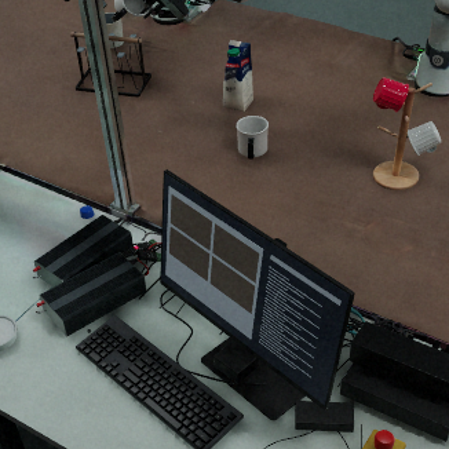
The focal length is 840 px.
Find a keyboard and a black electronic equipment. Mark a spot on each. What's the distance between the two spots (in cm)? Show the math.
Keyboard: at (160, 382), depth: about 192.5 cm
Black electronic equipment: at (445, 386), depth: about 175.9 cm
Difference in the image plane: about 59.7 cm
Depth difference = 192.5 - 175.9 = 16.6 cm
Distance = sqrt(difference in the image plane^2 + depth difference^2) = sqrt(59.7^2 + 16.6^2) = 62.0 cm
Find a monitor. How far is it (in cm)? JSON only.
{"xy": [289, 321], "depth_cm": 170.7}
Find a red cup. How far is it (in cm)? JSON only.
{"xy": [382, 98], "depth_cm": 218.1}
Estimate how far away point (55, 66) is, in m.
2.960
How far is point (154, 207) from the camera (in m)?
2.381
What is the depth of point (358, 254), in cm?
218.4
